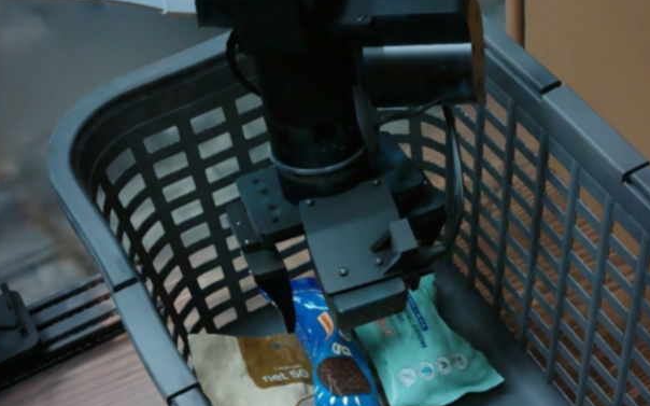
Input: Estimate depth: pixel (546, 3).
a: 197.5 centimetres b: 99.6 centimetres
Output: b
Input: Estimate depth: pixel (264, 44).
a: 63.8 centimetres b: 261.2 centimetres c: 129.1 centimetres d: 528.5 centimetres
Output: a
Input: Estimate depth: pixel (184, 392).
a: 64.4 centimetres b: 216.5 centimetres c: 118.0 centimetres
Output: a
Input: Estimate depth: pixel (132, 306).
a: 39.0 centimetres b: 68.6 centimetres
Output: b
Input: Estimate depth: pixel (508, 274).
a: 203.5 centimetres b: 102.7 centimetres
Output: b
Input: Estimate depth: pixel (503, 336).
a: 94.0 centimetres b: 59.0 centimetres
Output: a
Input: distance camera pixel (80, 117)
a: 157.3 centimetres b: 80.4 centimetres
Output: b
